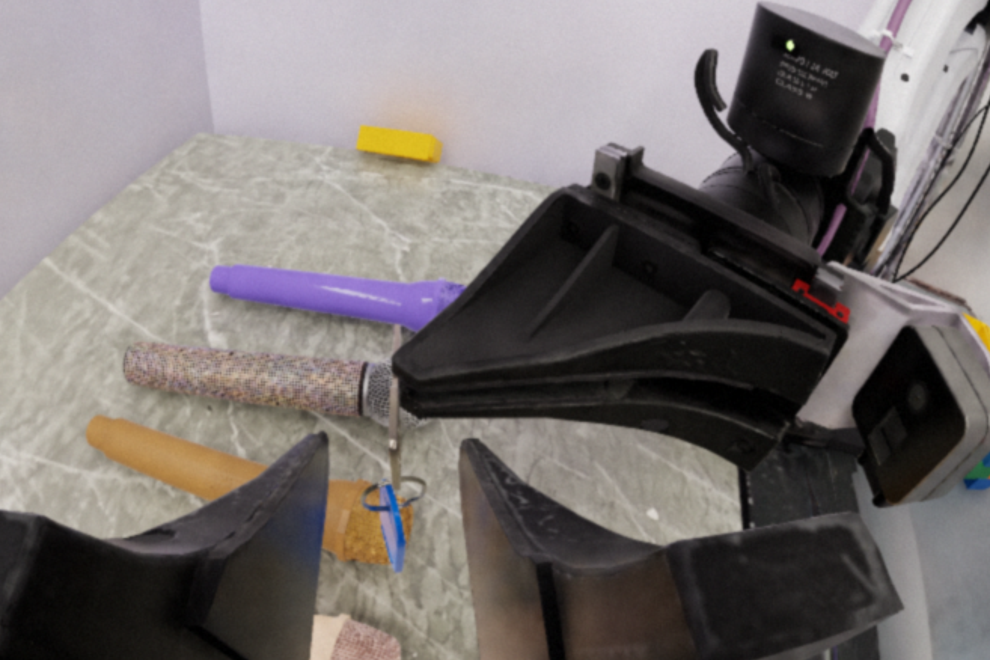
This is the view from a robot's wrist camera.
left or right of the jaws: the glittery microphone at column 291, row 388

left

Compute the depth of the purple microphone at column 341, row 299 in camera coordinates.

43.3 centimetres

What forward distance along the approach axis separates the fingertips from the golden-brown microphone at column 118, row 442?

9.8 centimetres

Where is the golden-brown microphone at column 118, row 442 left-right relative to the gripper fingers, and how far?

left: 19.5 centimetres

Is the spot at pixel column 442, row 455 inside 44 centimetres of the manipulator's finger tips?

yes

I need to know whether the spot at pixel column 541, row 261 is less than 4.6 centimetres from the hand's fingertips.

no

